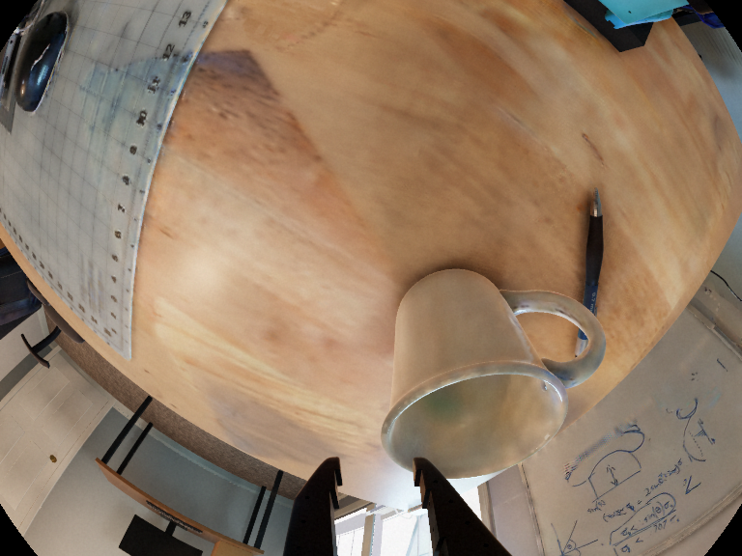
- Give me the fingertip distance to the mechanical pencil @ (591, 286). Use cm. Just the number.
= 17.4
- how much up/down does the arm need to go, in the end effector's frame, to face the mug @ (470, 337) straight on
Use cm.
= up by 4.3
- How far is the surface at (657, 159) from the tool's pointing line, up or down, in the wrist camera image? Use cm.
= up by 14.0
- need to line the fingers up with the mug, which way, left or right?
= right
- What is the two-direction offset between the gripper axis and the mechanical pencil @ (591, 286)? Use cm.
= right by 14.9, up by 4.6
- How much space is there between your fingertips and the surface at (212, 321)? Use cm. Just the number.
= 17.6
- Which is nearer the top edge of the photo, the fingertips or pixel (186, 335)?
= pixel (186, 335)
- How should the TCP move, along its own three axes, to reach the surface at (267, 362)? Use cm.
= left by 8.4, down by 3.3, forward by 12.4
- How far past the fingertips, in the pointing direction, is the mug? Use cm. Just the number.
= 2.3
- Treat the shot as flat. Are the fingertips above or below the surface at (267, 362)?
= below
